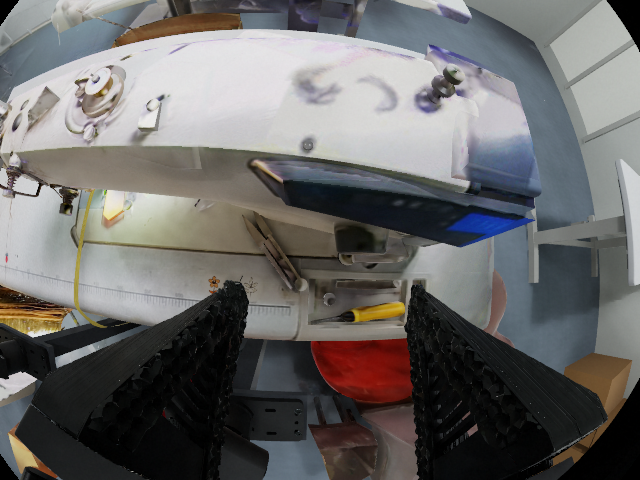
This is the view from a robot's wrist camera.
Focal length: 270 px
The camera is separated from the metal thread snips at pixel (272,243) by 34 centimeters.
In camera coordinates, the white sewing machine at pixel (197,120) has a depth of 13 centimeters.
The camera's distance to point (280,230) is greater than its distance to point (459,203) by 18 centimeters.
